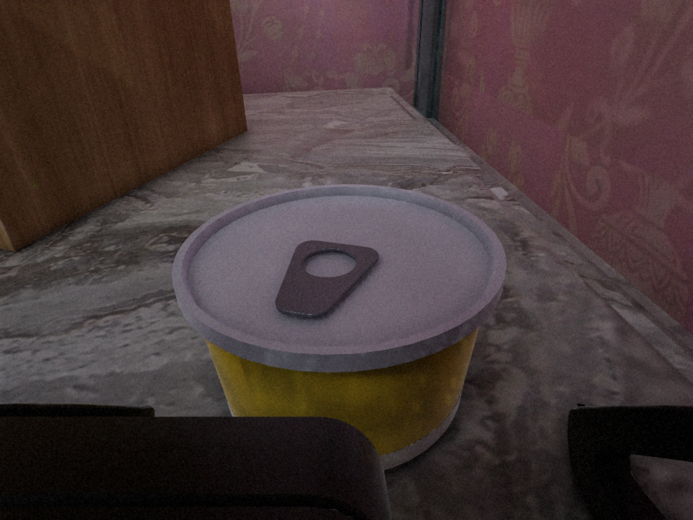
Question: Depth difference? pixel (x=259, y=219) vs. pixel (x=196, y=282). I need it in cm. Just the number.
Answer: 2.6

Question: What is the depth value of pixel (x=41, y=123) in cm? Just the number.
Answer: 19.8

Question: Find the depth of the yellow can at (x=385, y=309). I need it in cm. Just the number.
Answer: 8.7

